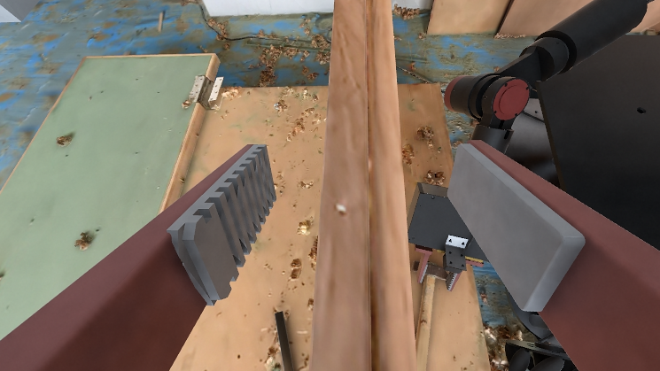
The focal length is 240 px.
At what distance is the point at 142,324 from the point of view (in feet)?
0.111

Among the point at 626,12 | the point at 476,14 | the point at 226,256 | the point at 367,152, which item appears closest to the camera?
the point at 226,256

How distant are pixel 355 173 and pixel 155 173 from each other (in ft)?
2.048

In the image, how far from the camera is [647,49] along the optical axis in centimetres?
42.1

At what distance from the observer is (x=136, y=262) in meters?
0.034

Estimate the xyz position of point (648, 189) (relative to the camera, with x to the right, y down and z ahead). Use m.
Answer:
(0.449, 0.006, 0.326)

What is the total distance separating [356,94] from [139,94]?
799 millimetres

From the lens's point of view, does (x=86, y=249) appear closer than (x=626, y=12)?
No

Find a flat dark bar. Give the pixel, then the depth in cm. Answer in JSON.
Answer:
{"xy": [286, 359], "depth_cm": 39.9}

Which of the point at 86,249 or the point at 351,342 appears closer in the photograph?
the point at 351,342

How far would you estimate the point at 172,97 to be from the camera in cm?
63.6

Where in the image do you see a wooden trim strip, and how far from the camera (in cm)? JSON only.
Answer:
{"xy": [337, 227], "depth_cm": 6.5}

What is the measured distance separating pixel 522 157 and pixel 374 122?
62.8 centimetres

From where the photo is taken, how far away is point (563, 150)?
0.359 m

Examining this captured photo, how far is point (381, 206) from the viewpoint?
78 millimetres

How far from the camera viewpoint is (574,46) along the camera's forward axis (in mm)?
281

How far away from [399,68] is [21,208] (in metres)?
1.095

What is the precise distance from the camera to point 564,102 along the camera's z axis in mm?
393

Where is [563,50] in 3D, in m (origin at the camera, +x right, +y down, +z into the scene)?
(0.287, -0.166, 0.285)
